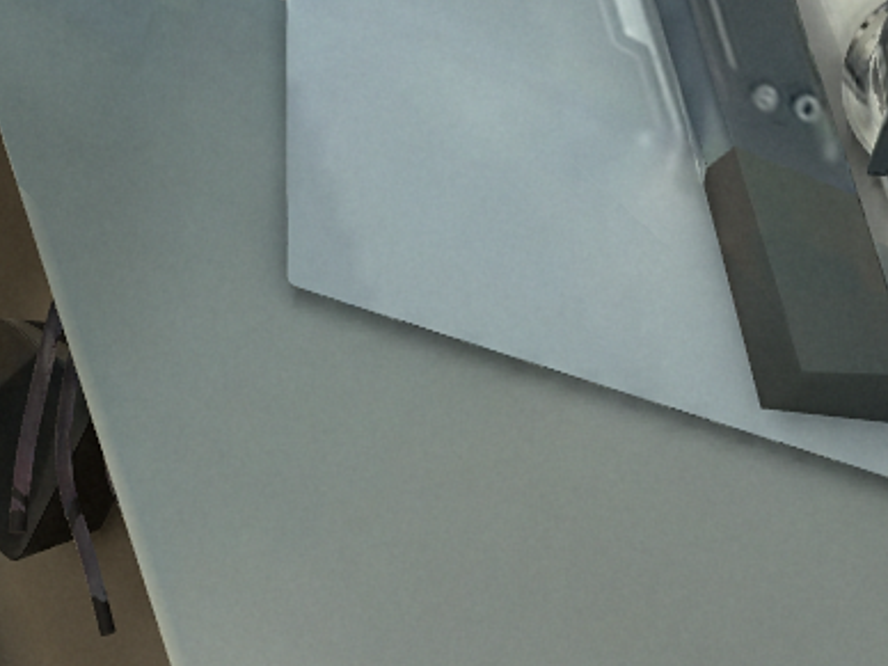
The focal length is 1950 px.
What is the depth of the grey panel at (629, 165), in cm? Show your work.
True size ~ 19.6 cm
Edges: (288, 275), (828, 102)
Size in the image = sqrt((828 - 288)**2 + (275 - 102)**2) = 567 px
Depth = focal length * true size / size in the image = 1950 * 19.6 / 567 = 67.4 cm
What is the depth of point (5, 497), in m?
1.20
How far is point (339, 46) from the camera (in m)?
0.69
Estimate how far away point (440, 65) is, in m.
0.69
